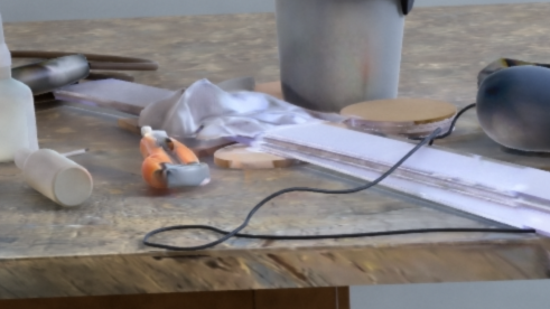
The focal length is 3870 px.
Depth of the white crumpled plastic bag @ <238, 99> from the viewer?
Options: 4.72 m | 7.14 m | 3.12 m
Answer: 3.12 m
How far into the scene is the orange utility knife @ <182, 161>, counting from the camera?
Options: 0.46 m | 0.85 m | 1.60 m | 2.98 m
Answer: 2.98 m
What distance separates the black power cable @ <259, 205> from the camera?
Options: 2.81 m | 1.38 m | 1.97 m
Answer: 2.81 m
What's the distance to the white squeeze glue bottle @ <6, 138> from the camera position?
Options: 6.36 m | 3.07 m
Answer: 3.07 m
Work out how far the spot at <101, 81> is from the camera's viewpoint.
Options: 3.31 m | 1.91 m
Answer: 3.31 m
